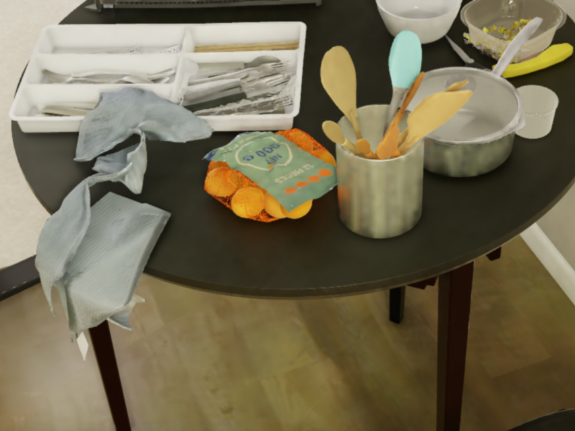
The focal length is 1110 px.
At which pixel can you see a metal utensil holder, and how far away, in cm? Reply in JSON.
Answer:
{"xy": [375, 213], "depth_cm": 166.6}

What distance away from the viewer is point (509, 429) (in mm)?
1767

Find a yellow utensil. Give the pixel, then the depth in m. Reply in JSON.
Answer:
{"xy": [555, 53], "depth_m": 1.999}

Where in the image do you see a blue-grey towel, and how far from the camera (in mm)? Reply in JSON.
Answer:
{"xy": [93, 283], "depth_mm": 1674}

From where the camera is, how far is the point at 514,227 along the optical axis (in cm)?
170.3

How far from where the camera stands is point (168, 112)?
1.874 metres

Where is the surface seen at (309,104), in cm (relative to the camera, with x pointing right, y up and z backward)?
(3.8, 19.8, -196.1)

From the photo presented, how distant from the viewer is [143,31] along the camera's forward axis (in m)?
2.100

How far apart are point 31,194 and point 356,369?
1036 millimetres

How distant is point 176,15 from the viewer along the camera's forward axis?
2197 mm

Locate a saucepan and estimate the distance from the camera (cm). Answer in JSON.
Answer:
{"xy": [480, 153], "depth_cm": 175.1}

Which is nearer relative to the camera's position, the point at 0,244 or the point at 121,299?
the point at 121,299

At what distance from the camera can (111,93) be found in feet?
6.280

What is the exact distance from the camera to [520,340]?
2.482 metres

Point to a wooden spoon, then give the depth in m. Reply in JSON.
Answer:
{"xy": [342, 68], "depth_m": 1.658}

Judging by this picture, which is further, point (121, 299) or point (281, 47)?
point (281, 47)

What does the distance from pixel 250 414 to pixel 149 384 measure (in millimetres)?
243

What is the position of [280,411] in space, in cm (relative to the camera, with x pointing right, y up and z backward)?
(-1.6, -42.1, -238.0)

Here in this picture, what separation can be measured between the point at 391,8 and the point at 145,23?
0.483m

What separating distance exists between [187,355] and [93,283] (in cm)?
86.4

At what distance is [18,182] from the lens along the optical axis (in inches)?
117.02

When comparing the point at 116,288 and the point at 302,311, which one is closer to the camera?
the point at 116,288
